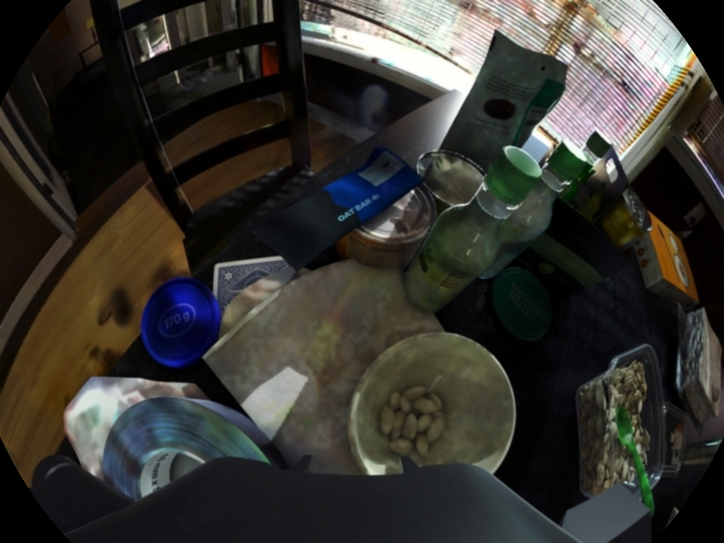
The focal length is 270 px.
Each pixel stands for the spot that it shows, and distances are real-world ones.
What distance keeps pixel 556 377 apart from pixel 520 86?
12.03 inches

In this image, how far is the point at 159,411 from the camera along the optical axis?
5.29 inches

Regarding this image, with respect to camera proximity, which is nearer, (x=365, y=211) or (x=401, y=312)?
(x=365, y=211)

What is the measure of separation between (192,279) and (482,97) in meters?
0.323

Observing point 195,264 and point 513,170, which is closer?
point 513,170

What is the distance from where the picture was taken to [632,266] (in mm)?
344

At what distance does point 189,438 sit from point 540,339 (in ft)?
1.095

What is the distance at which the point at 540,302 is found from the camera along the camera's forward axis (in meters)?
0.265

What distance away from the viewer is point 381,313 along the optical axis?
0.760 feet

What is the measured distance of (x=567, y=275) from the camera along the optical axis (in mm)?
257

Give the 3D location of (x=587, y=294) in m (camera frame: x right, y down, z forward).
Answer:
(0.316, 0.032, 0.292)

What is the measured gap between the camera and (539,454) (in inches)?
7.57

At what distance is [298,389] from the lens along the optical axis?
0.197 metres

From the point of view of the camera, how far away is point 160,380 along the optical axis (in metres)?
0.183

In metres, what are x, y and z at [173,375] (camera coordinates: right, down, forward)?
(-0.164, 0.091, 0.188)

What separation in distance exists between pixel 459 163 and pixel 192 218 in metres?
0.623

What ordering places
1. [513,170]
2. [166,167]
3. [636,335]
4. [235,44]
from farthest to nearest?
1. [166,167]
2. [235,44]
3. [636,335]
4. [513,170]

